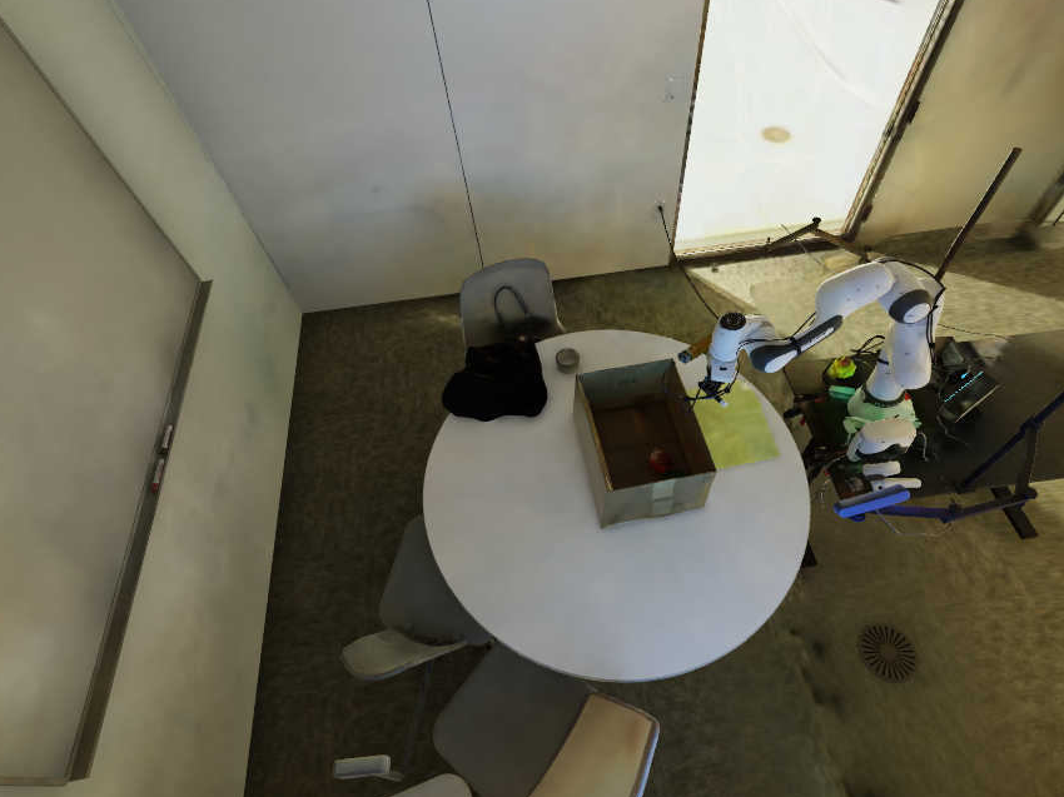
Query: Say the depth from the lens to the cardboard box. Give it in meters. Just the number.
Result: 2.17
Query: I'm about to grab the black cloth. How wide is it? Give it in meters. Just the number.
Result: 0.41
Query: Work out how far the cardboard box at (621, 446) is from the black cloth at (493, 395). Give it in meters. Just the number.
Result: 0.53
